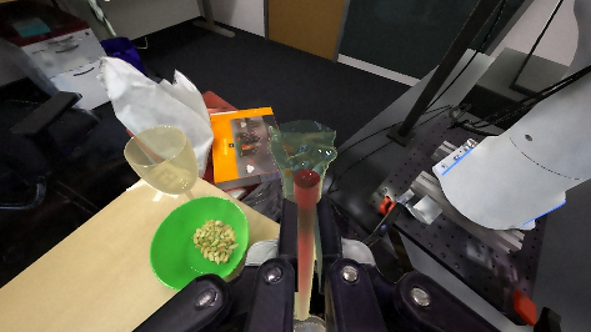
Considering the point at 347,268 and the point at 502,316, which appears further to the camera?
the point at 502,316

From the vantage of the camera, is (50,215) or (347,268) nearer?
(347,268)

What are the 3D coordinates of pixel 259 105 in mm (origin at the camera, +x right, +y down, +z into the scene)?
(-318, -548, 1862)

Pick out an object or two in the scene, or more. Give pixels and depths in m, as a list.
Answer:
- wine glass (179,175): 0.306 m
- green bowl (178,240): 0.395 m

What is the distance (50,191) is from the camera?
3.597ft

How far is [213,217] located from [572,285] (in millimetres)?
699

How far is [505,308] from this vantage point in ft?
1.134

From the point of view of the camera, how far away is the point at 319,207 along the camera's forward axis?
92mm

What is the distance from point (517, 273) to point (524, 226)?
90 millimetres

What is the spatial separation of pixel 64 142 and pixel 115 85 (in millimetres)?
684

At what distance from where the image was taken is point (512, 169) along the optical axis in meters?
0.309

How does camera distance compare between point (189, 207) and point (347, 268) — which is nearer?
point (347, 268)

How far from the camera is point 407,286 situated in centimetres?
5.9

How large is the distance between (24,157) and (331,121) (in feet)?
5.735

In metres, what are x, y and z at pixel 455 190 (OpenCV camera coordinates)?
(0.306, 0.045, 0.393)

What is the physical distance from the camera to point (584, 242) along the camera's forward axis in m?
0.442

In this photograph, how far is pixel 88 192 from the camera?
1.252 m

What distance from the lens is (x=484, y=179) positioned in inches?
13.67
